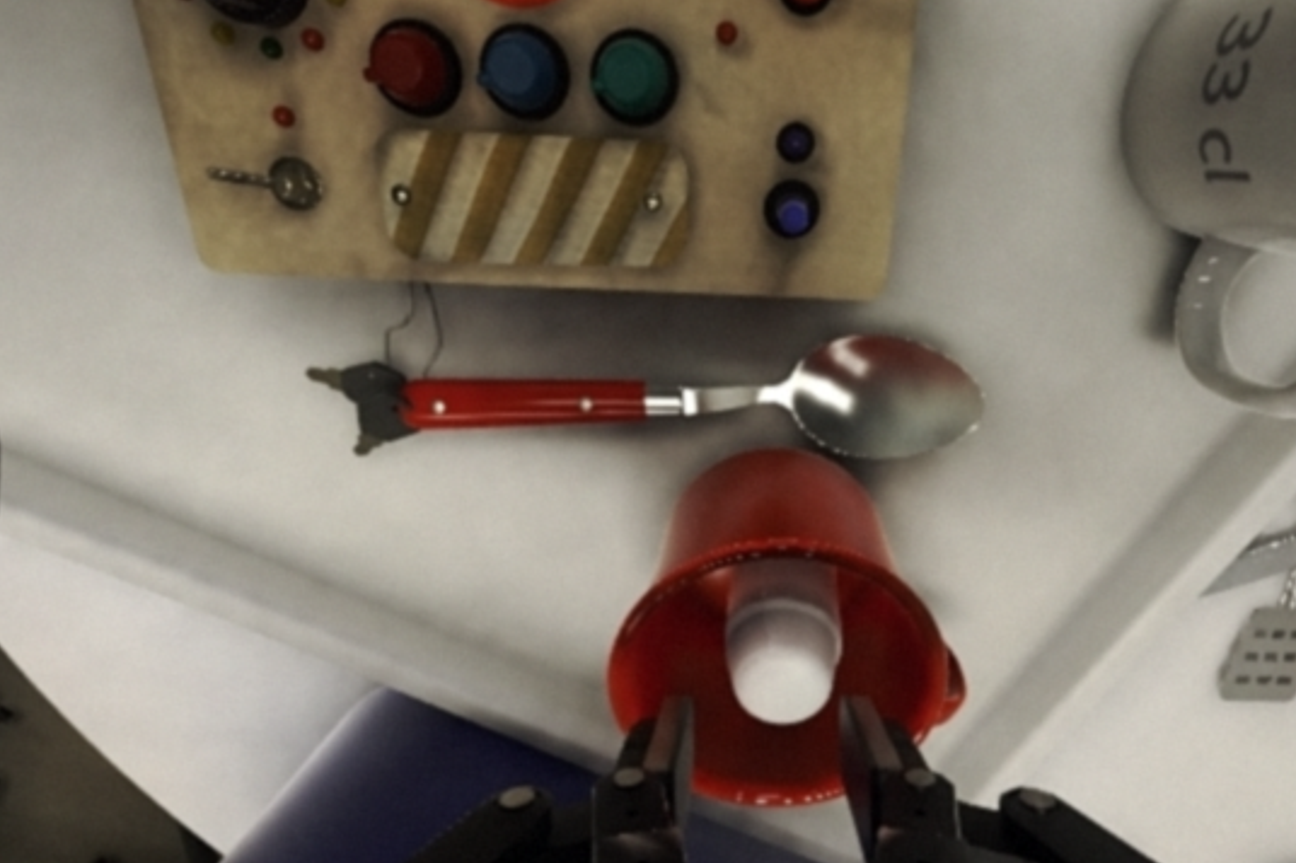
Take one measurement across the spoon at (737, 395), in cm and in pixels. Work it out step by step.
Actual size ~ 18.8 cm
Edges: (403, 395), (981, 395)
Size in the image = 981 - 403 = 578 px
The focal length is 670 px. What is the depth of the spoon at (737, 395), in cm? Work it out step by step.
Depth = focal length * actual size / size in the image = 670 * 18.8 / 578 = 21.8 cm
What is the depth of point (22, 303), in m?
0.225
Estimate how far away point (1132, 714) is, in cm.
29.1
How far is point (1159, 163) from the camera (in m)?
0.185
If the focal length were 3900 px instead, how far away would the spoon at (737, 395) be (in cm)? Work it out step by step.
Depth = focal length * actual size / size in the image = 3900 * 18.8 / 578 = 126.9 cm
